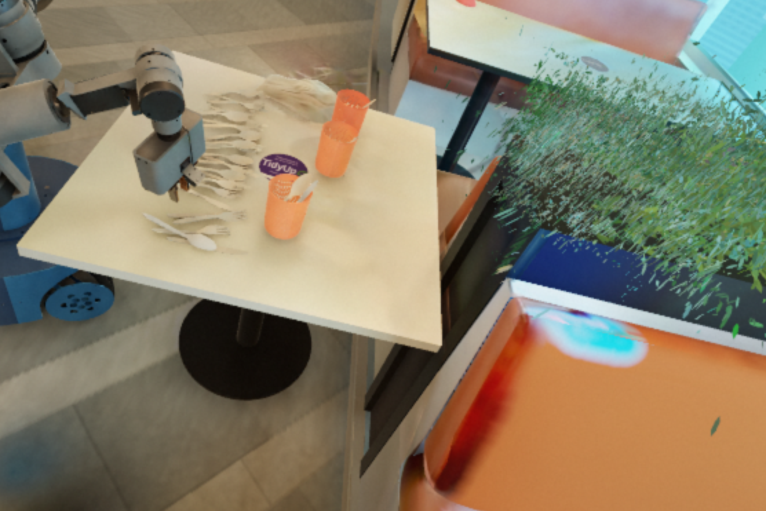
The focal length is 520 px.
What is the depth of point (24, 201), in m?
1.453
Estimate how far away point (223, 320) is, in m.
1.767
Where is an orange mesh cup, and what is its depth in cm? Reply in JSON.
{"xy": [283, 226], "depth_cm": 105.8}
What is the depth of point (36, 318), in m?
1.540
